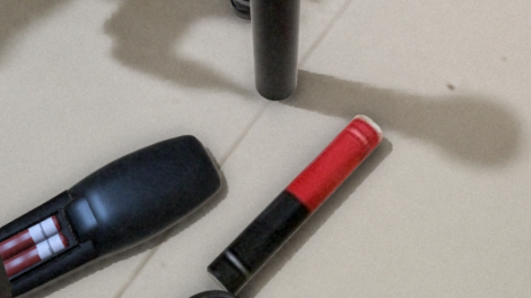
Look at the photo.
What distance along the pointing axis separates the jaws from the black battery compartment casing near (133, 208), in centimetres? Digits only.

24.4

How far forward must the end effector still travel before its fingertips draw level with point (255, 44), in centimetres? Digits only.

30.5

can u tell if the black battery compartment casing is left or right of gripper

left

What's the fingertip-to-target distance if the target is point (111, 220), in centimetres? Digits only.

36.1

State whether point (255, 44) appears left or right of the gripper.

left

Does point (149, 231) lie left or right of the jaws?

left

